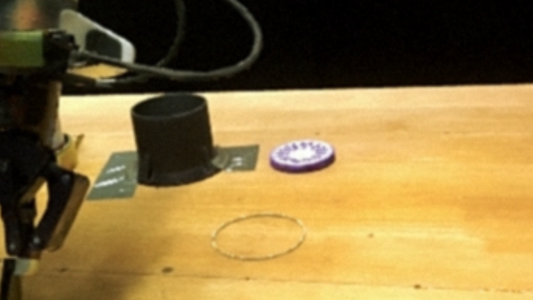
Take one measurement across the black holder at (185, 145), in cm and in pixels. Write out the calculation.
Actual size: about 7.9 cm
Opposite edges: (135, 145), (212, 134)
Size in the image = sqrt((212 - 135)^2 + (145 - 134)^2) = 78 px
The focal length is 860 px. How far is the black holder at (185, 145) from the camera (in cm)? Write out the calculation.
Distance from the camera = focal length * actual size / size in the image = 860 * 7.9 / 78 = 87.1 cm
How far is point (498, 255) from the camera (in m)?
0.65
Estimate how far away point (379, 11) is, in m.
1.29
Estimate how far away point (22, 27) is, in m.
0.60
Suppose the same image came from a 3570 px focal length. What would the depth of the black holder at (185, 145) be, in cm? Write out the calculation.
Distance from the camera = focal length * actual size / size in the image = 3570 * 7.9 / 78 = 361.6 cm
